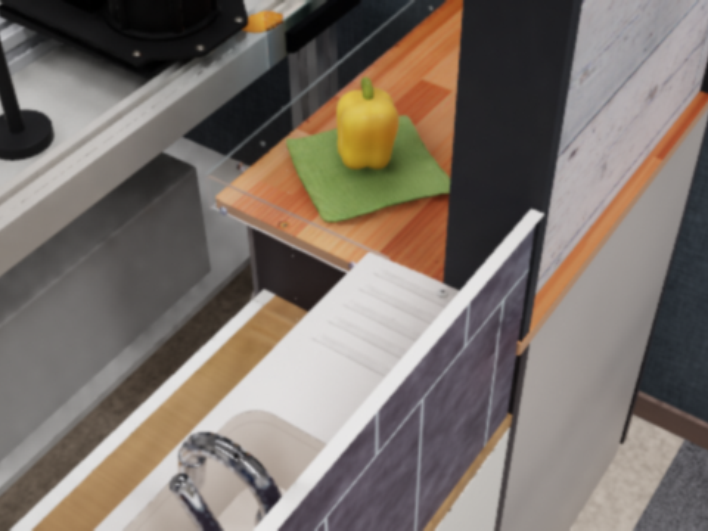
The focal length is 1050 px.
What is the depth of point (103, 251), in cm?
104.6
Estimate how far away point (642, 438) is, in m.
1.285
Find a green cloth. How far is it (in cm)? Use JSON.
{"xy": [407, 174], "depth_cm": 81.4}
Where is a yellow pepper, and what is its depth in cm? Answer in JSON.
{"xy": [366, 134], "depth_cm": 78.6}
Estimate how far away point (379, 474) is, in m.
0.567
